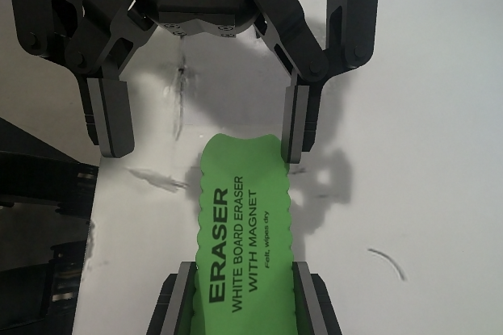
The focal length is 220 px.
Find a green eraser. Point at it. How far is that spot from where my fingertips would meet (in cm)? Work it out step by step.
Where the fingertips would meet: pixel (244, 278), depth ≈ 11.7 cm
Green eraser: pixel (238, 313), depth ≈ 10.9 cm
Ahead = object depth - fingertip depth = 10.9 - 11.7 = -0.8 cm
Right of the fingertips ≈ -0.3 cm
Down from the fingertips ≈ 1.4 cm
Total distance = √(ahead² + right² + down²) = √((-0.8)² + (-0.3)² + 1.4²) = 1.6 cm
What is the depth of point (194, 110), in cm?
24.8
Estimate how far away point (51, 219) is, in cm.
93.4
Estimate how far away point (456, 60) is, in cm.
27.8
